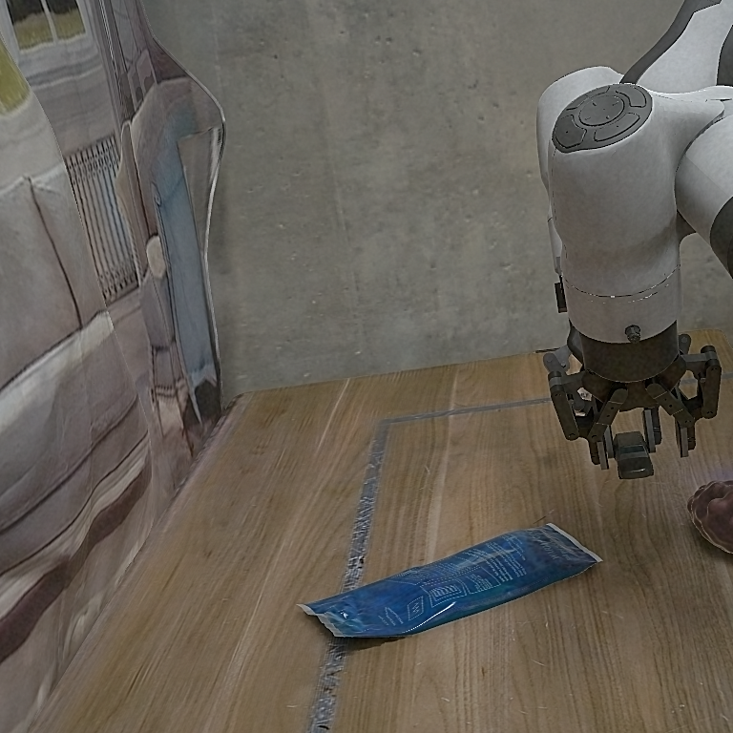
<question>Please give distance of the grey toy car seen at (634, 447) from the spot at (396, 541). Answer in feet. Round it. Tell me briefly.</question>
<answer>Close to 1 foot.</answer>
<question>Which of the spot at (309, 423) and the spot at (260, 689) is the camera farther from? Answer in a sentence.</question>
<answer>My answer is the spot at (309, 423).</answer>
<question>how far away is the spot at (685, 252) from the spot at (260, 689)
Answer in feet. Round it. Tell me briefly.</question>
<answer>Close to 3 feet.</answer>
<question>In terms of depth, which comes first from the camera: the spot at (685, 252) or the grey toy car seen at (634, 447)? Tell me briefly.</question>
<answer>Going with the grey toy car seen at (634, 447).</answer>
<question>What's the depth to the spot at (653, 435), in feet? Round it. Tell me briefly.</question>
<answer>Around 4 feet.</answer>
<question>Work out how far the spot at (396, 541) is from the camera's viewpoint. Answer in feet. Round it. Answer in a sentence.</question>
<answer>I'd estimate 5 feet.</answer>
